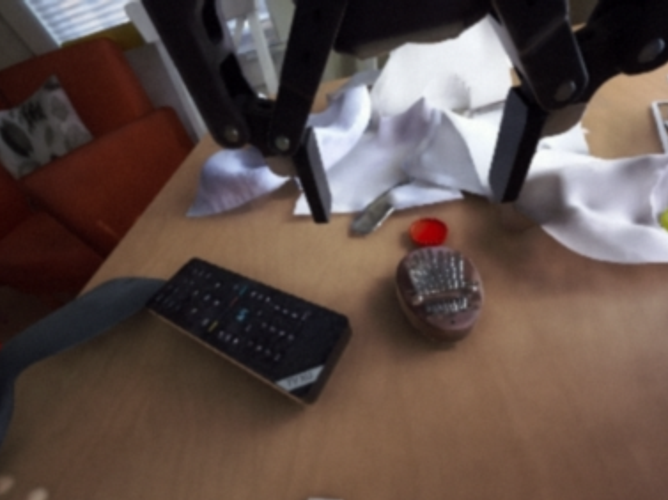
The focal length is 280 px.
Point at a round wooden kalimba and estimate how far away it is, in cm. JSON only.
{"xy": [426, 296], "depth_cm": 16.9}
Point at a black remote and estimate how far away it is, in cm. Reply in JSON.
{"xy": [279, 350], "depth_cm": 16.6}
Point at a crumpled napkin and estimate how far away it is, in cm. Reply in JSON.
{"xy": [594, 210], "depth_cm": 18.7}
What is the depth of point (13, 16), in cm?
102.9
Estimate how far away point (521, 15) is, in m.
0.068
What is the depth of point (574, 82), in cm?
8.2
